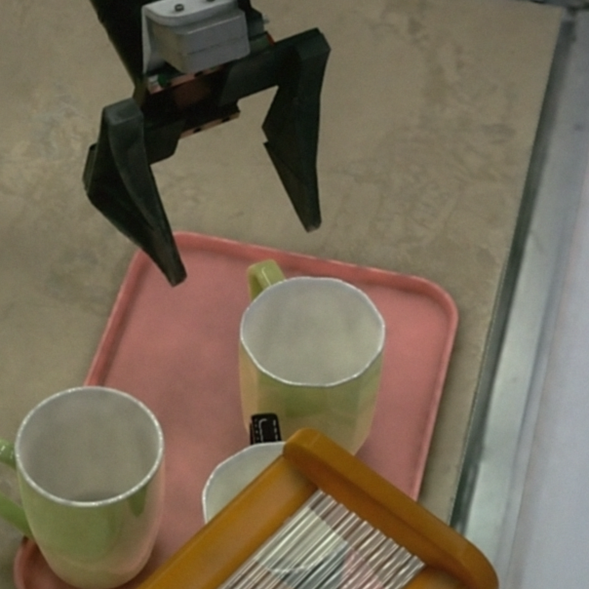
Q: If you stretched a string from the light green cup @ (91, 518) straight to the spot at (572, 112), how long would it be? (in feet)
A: 2
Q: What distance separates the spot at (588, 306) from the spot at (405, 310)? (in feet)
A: 2
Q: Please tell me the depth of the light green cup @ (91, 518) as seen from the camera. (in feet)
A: 3
